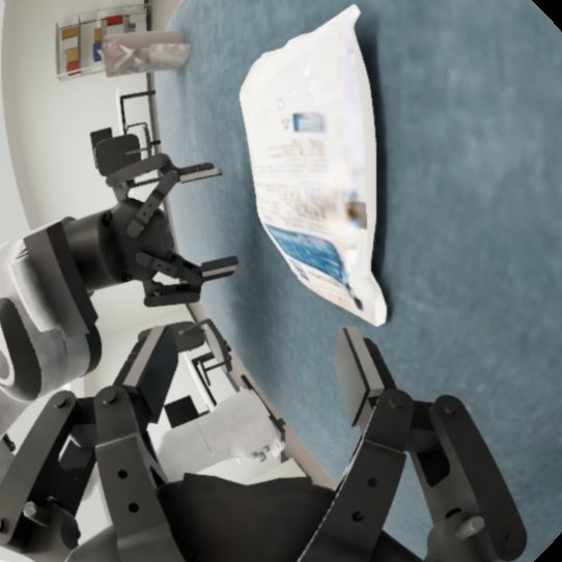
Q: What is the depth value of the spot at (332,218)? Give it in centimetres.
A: About 13.9cm from the camera.
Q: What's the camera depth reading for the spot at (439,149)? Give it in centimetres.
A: Around 10.2cm.
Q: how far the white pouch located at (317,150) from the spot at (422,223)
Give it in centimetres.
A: Roughly 6.6cm.
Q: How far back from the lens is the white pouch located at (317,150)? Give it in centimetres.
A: Roughly 12.4cm.
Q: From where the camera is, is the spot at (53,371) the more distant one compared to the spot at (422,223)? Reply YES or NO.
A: YES
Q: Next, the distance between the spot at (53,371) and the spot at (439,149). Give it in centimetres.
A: I'd say 35.3cm.
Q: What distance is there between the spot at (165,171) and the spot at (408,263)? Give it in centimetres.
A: About 20.3cm, straight-line.
